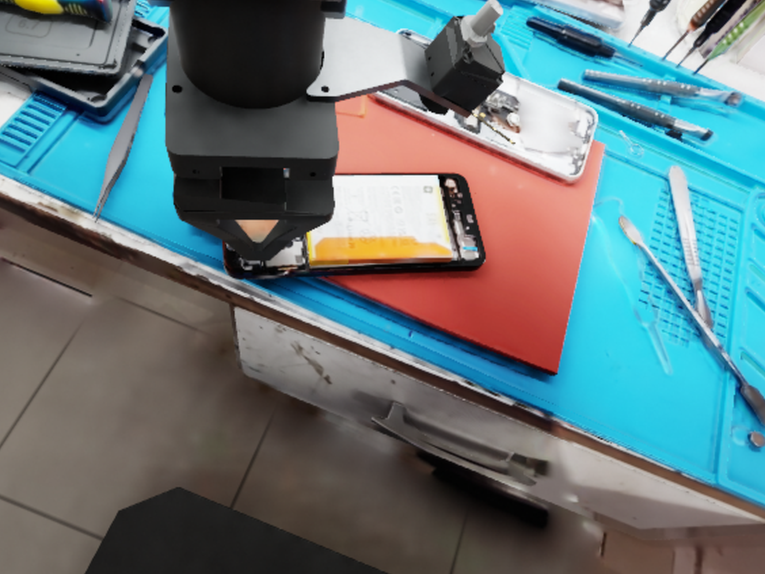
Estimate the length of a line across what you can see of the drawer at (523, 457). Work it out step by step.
Physical size ≈ 39.1 cm
Edges: (238, 340), (717, 537)
Apparent size = sqrt((717 - 238)^2 + (537 - 340)^2) = 518 px
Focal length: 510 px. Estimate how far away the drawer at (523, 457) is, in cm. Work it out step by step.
Depth = focal length * physical size / apparent size = 510 * 39.1 / 518 = 38.5 cm
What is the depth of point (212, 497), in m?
1.000
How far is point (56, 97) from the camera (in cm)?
33.6
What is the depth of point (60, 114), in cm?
33.4
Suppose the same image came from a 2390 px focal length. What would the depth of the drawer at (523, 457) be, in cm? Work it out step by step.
Depth = focal length * physical size / apparent size = 2390 * 39.1 / 518 = 180.4 cm
